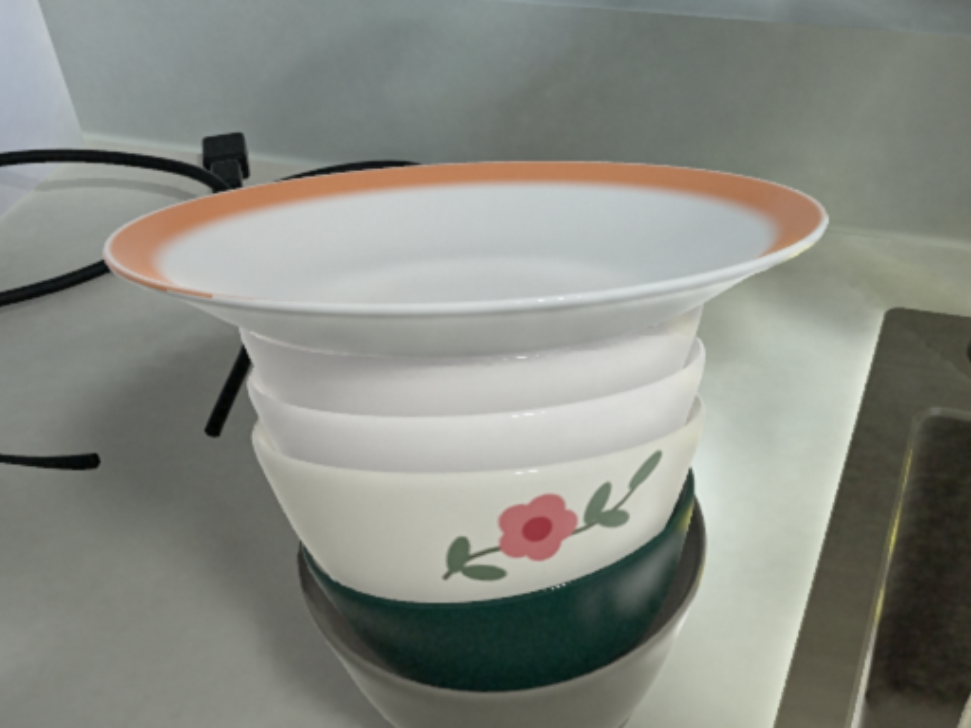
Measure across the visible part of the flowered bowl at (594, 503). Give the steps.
Actual size ≈ 10.7 cm
Edges: (286, 515), (680, 491)
Size in the image = √((680 - 286)² + (515 - 491)²) = 395 px
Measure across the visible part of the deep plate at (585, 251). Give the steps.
Actual size ≈ 16.7 cm
Edges: (117, 276), (813, 243)
Size in the image = √((813 - 117)² + (276 - 243)²) = 697 px
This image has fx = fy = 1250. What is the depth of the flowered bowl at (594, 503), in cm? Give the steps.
Depth = focal length · actual size / size in the image = 1250 · 10.7 / 395 = 33.9 cm
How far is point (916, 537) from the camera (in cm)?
56.2
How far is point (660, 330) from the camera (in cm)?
31.5
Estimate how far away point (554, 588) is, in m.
0.325
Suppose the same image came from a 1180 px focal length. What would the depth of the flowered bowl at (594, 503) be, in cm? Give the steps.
Depth = focal length · actual size / size in the image = 1180 · 10.7 / 395 = 32.0 cm
